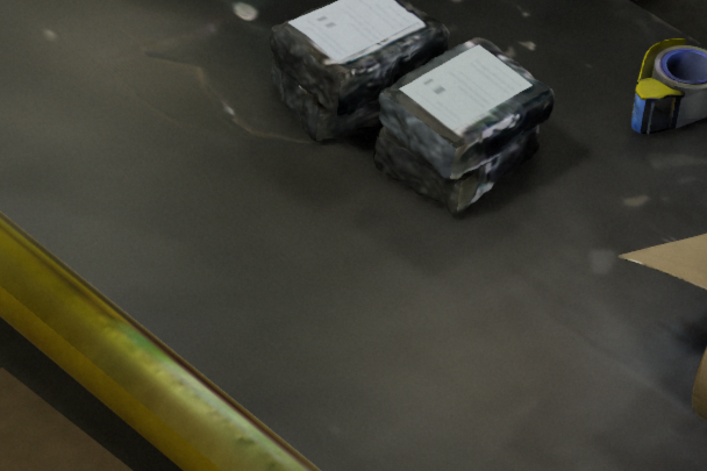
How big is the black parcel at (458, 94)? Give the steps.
True size ≈ 15.1 cm
Edge pixels: (434, 58), (499, 155)
Size in the image = √((499 - 434)² + (155 - 58)²) = 117 px
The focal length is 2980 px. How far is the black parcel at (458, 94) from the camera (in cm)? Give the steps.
Depth = focal length × true size / size in the image = 2980 × 15.1 / 117 = 384.6 cm
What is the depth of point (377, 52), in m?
3.666
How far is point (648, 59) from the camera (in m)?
3.830
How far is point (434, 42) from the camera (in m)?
3.714
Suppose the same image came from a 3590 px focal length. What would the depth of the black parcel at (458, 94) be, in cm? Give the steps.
Depth = focal length × true size / size in the image = 3590 × 15.1 / 117 = 463.3 cm
